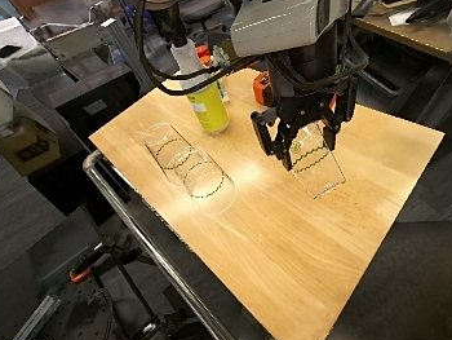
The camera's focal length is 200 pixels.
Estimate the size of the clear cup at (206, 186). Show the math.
True size ≈ 13.0 cm
Edge pixels: (175, 155), (228, 208)
Size in the image = √((228 - 175)² + (208 - 155)²) = 75 px
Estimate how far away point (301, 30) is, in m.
0.130
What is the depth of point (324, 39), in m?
0.181
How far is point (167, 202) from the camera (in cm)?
40.1
